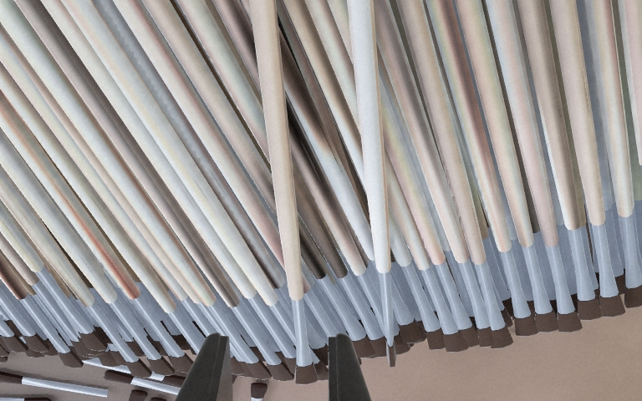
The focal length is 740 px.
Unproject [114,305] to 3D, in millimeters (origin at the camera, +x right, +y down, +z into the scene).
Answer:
(-56, 28, 198)

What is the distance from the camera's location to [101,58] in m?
0.129

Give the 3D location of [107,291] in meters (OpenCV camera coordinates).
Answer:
(-0.056, 0.024, 0.194)

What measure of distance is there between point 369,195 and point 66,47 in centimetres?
6.6

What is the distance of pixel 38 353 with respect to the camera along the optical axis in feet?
0.835

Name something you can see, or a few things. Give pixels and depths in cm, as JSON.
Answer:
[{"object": "thin beige stick", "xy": [370, 105], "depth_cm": 13.6}]

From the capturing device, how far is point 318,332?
0.698ft

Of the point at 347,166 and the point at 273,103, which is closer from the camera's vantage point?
the point at 273,103

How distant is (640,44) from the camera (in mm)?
135

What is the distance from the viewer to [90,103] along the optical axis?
13.7cm

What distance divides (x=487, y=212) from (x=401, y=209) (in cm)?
2.1

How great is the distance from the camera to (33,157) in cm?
15.6

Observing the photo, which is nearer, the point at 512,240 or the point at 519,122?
the point at 519,122

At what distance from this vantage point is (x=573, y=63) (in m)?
0.134

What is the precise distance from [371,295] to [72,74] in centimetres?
9.3

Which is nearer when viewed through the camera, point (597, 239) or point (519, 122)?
point (519, 122)

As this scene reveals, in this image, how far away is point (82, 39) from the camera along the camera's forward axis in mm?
127
